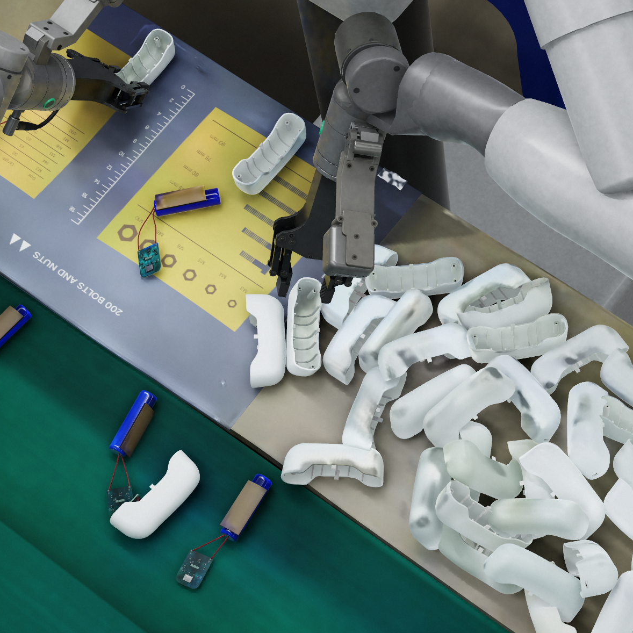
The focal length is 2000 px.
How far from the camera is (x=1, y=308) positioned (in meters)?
2.04

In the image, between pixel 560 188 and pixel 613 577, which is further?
pixel 613 577

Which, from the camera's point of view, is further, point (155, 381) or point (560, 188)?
point (155, 381)

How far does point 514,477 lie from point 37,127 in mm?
588

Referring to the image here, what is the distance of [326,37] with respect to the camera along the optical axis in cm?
196.6

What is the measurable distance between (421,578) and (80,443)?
36.5 centimetres

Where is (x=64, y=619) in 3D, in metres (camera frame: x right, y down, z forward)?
(-0.238, 0.286, 1.892)

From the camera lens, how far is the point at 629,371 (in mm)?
1894

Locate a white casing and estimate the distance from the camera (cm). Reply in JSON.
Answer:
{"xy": [300, 339], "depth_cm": 197.7}

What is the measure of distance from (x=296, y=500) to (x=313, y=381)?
4.77 inches

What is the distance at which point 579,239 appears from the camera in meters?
1.59

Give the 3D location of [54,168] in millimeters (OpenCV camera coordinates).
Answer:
(-275, -155, 2098)

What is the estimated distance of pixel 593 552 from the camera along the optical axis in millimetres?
1799

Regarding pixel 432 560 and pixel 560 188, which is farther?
pixel 432 560

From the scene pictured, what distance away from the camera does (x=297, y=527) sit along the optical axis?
1.91 metres

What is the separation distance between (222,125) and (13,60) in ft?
1.02

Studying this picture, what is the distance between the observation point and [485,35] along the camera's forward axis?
3.00 m

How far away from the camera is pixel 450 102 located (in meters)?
1.68
